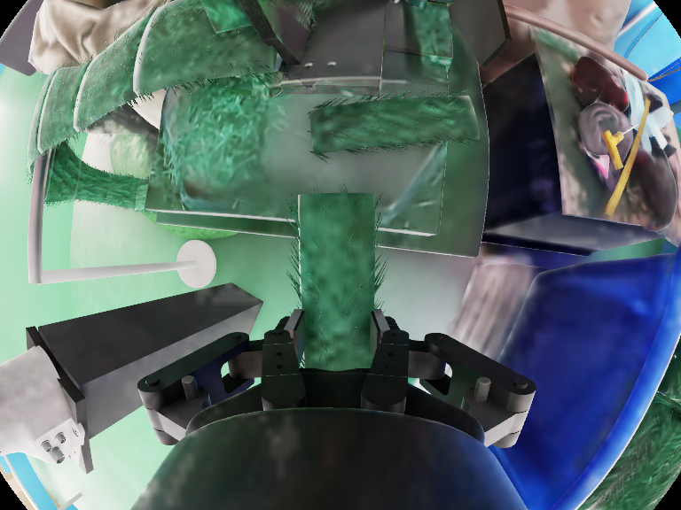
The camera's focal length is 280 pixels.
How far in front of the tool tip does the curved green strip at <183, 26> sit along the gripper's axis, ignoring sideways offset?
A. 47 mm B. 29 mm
B. 29 mm
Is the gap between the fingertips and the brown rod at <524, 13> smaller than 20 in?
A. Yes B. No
A. Yes
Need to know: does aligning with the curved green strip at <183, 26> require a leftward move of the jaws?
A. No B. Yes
B. Yes
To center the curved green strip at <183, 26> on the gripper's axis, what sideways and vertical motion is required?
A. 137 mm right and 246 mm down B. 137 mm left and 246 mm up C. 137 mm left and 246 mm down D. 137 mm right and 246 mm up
B. 137 mm left and 246 mm up
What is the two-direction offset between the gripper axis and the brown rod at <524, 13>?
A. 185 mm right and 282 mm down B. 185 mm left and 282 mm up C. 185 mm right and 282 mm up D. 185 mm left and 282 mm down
C. 185 mm right and 282 mm up
